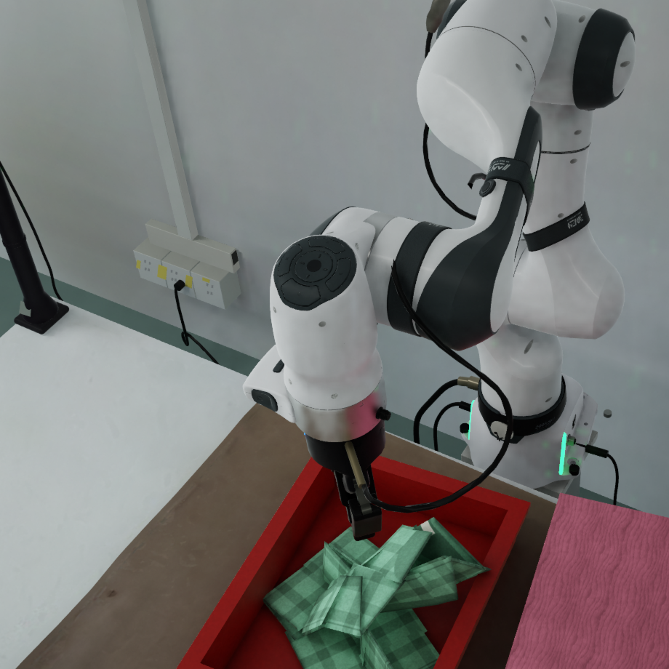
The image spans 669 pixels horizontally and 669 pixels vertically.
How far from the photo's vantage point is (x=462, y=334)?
0.976 metres

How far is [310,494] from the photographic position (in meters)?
1.510

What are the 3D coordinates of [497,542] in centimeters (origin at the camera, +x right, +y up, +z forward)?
(19.8, -25.3, 141.2)

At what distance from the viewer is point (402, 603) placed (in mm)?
1385

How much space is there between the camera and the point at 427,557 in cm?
140.5

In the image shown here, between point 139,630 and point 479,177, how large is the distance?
73.5 centimetres

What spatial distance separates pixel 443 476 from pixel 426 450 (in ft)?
0.425

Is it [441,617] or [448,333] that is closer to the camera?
[448,333]

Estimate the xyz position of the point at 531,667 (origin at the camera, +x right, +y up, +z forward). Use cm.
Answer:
(21.4, -36.2, 125.9)

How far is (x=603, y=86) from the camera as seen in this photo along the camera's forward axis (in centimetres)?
121.8

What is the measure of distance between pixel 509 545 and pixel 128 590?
1.614ft

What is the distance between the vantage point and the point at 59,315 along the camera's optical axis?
74.65 inches

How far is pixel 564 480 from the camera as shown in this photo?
1.702m

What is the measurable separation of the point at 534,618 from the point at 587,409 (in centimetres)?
52.5

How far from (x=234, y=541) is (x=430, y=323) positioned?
26.08 inches

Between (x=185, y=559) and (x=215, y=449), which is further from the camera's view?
(x=215, y=449)

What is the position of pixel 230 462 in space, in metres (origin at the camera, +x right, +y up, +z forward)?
(-0.146, -0.181, 1.640)

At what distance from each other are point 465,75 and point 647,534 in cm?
60.7

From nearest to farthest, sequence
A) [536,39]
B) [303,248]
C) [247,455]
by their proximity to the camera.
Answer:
1. [303,248]
2. [536,39]
3. [247,455]

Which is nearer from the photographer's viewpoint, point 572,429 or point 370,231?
point 370,231

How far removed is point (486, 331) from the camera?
0.984 meters

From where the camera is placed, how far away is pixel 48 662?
1.429 meters

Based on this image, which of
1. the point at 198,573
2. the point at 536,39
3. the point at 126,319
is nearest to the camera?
the point at 536,39
